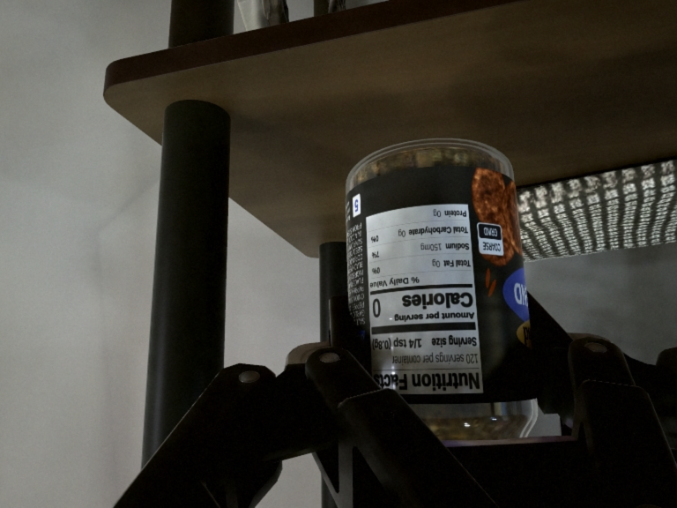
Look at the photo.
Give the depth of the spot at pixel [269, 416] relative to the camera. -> About 11.3 cm
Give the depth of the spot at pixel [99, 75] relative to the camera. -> About 74.0 cm
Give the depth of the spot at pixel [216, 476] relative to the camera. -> About 9.2 cm
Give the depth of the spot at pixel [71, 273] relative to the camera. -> About 67.3 cm
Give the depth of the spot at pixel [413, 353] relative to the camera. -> About 12.8 cm
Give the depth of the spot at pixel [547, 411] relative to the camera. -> About 13.6 cm
